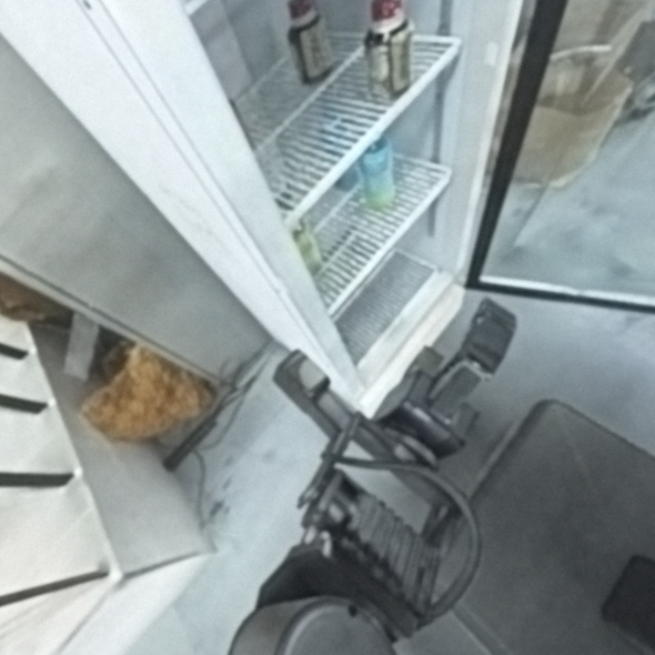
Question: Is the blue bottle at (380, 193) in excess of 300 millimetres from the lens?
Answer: yes

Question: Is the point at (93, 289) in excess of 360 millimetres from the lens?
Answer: yes

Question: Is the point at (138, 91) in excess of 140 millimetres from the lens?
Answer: yes

